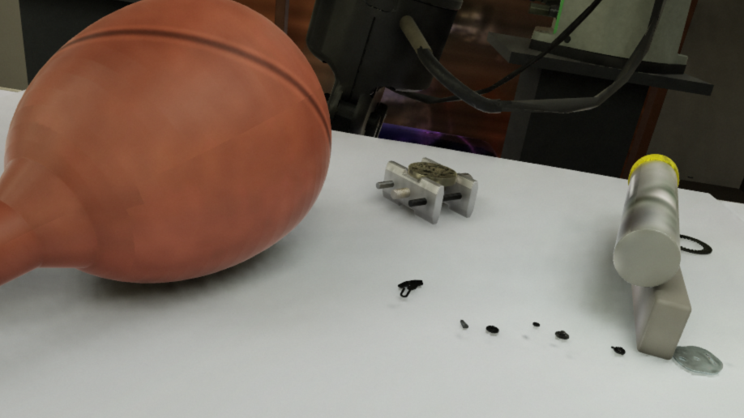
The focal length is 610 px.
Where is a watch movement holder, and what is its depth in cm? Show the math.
Position in the image: (416, 189)
Endpoints: (385, 173), (474, 208)
Apparent size = √((474 - 385)² + (208 - 173)²) = 96 px
Actual size ≈ 3.2 cm
Depth = focal length · actual size / apparent size = 610 · 3.2 / 96 = 20.3 cm
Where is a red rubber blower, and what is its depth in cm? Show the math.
Position in the image: (187, 171)
Endpoints: (73, 36), (113, 280)
Apparent size = √((113 - 73)² + (280 - 36)²) = 247 px
Actual size ≈ 4.7 cm
Depth = focal length · actual size / apparent size = 610 · 4.7 / 247 = 11.6 cm
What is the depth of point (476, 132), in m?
1.356
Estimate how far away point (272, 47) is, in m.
0.127
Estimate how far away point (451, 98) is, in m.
0.471
